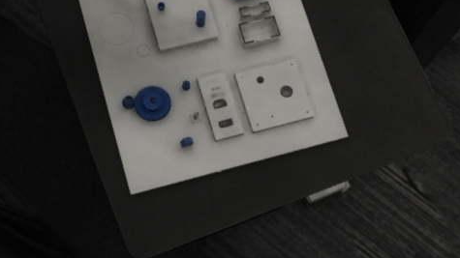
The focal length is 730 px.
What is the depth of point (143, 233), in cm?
120.0
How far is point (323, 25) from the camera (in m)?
1.318
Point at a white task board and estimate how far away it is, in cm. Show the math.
Position in the image: (260, 94)
Endpoints: (103, 93), (313, 37)
Size in the image = sqrt((313 - 103)^2 + (93 - 37)^2) = 217 px
Real size ≈ 38.3 cm
Distance from the camera = focal length * real size / size in the image = 730 * 38.3 / 217 = 128.8 cm
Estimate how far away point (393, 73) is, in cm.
130.2
